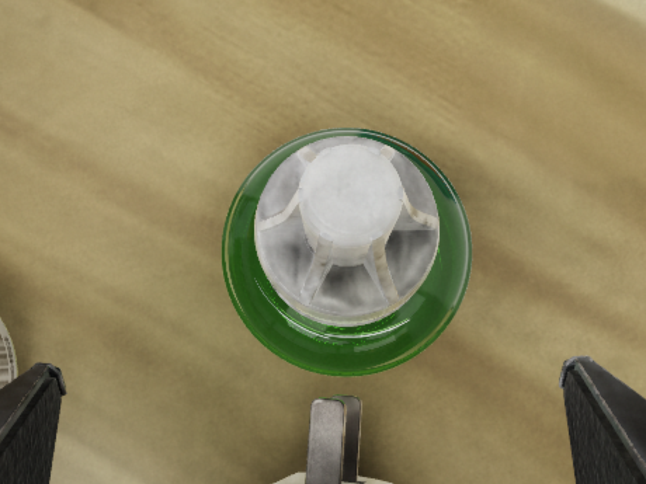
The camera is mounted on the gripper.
Is the separation between the surface at x=141, y=112 and the camera under 42 centimeters? Return a boolean.
=> true
Determine the additional camera distance of the surface at x=110, y=292 over the surface at x=629, y=411.
=> about 8.4 centimeters
Find the distance between the surface at x=274, y=455 and the camera.
=> about 16.4 centimeters
Using depth, how far is the surface at x=211, y=466 from the surface at x=620, y=119?
=> about 11.3 centimeters
The surface at x=620, y=119 — depth?
=> about 17.1 centimeters
I want to know how far the surface at x=211, y=466 is from the camera.
=> about 16.4 centimeters
How far does the surface at x=194, y=124 lie from the point of view of this shot?
=> about 17.4 centimeters
